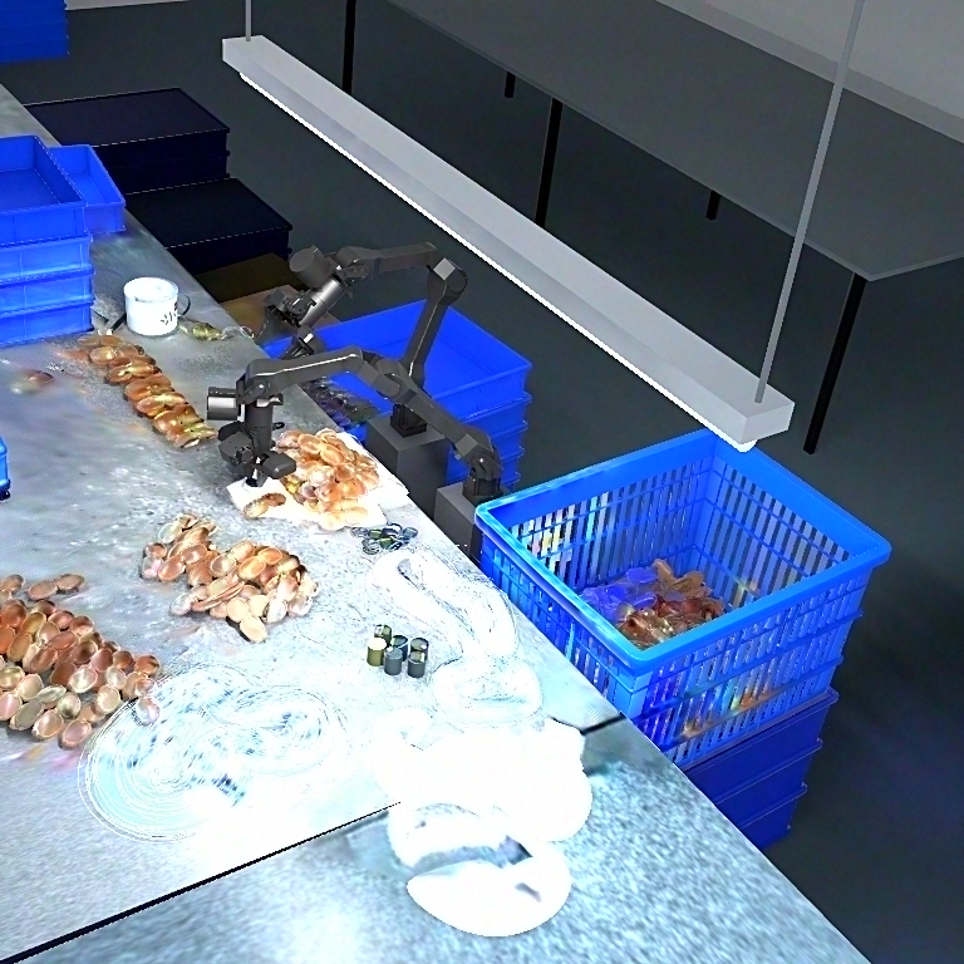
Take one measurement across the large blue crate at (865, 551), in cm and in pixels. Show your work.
Actual size ≈ 69.4 cm
Edge pixels: (595, 465), (819, 695)
Size in pixels = √((819 − 595)² + (695 − 465)²) = 321 px
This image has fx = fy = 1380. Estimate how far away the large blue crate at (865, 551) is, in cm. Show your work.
Distance = focal length × actual size ÷ size in pixels = 1380 × 69.4 ÷ 321 = 298.4 cm
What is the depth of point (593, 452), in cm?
448.8
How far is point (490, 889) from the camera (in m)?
2.085
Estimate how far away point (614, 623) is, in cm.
296.2
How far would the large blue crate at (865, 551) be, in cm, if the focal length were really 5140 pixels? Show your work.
Distance = focal length × actual size ÷ size in pixels = 5140 × 69.4 ÷ 321 = 1111.3 cm
